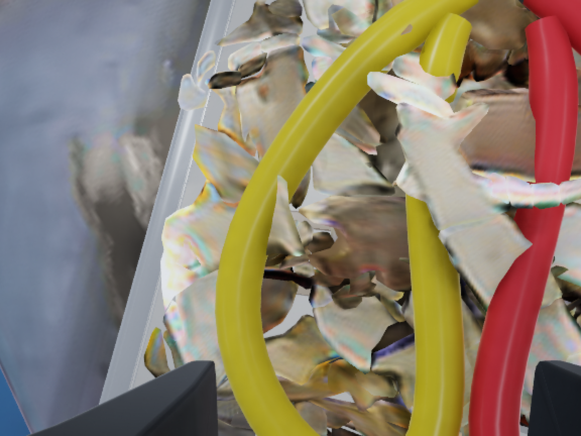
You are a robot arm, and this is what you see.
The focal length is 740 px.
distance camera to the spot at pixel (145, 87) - 26.8 cm
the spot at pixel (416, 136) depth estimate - 13.6 cm
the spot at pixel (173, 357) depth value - 19.7 cm
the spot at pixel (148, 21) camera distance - 27.8 cm
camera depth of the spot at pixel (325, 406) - 18.7 cm
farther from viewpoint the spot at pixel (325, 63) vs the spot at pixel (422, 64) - the spot at pixel (325, 63)
